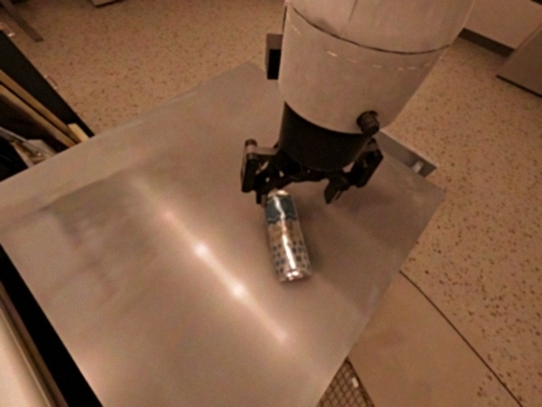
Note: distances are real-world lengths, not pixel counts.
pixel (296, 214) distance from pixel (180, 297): 21.2 centimeters
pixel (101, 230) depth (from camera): 34.3 centimeters
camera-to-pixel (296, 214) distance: 33.5 centimeters
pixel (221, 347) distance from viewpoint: 28.3 centimeters
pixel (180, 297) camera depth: 30.7 centimeters
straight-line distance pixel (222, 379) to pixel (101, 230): 29.0 centimeters
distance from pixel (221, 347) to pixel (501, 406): 150.0 centimeters
